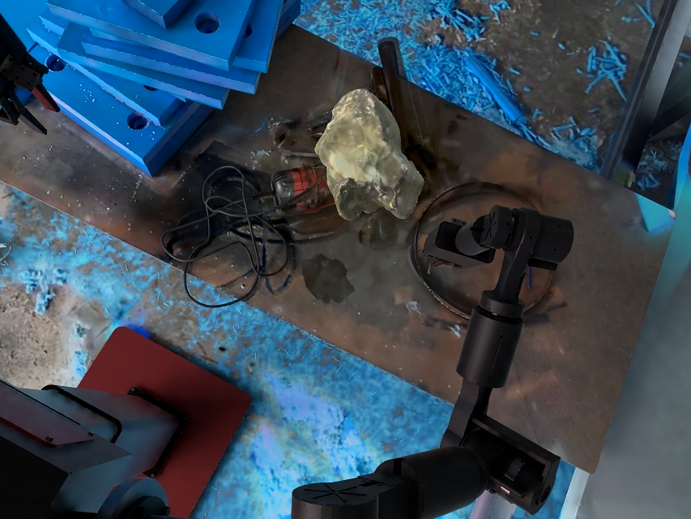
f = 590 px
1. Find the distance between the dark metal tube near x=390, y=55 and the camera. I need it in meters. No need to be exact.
1.3 m.
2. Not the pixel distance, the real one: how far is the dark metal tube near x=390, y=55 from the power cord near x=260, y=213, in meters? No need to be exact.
0.5 m.
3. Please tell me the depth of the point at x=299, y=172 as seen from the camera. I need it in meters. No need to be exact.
1.2 m.
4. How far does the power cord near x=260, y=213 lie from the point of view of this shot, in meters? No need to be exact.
1.1 m.
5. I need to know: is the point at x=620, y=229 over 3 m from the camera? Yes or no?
No.
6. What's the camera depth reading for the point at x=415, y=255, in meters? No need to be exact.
1.2 m.
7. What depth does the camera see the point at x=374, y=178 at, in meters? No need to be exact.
1.1 m.
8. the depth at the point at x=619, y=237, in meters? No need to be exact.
1.3 m.
